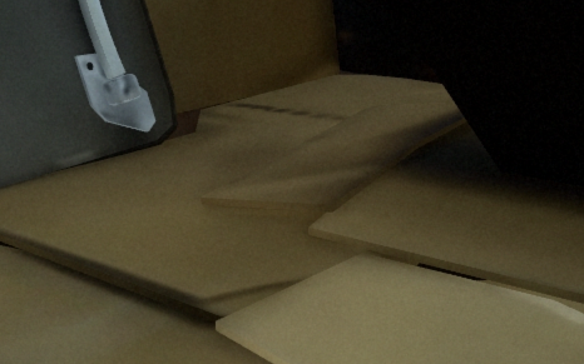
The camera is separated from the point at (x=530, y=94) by 49.5cm.
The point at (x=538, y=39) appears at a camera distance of 45.3cm.
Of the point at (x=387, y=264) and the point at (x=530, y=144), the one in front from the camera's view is the point at (x=387, y=264).
